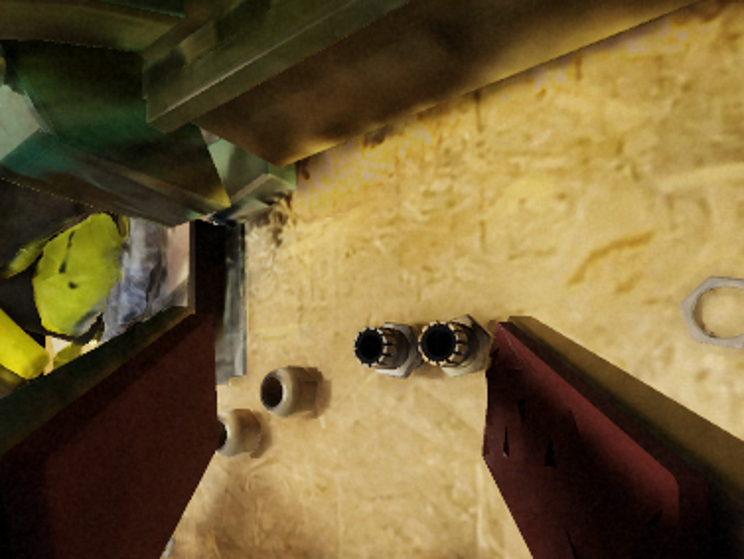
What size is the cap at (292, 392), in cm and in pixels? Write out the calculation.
Actual span ~ 3.4 cm
Opposite edges: (260, 392), (317, 392)
Span in pixels = 317 - 260 = 57 px
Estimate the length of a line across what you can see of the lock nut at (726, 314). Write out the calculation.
Actual span ~ 2.6 cm
Opposite edges: (726, 277), (726, 347)
Span in pixels = 347 - 277 = 70 px
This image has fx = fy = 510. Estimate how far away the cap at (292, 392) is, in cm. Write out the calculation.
Depth = focal length * actual span / span in pixels = 510 * 3.4 / 57 = 30.4 cm
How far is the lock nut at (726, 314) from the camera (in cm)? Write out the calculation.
Depth = focal length * actual span / span in pixels = 510 * 2.6 / 70 = 18.9 cm
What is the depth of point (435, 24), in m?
0.188
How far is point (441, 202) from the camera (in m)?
0.268
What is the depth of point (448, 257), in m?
0.262
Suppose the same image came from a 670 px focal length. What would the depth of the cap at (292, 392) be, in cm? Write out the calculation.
Depth = focal length * actual span / span in pixels = 670 * 3.4 / 57 = 40.0 cm
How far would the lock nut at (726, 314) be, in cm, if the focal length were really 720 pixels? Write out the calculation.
Depth = focal length * actual span / span in pixels = 720 * 2.6 / 70 = 26.7 cm
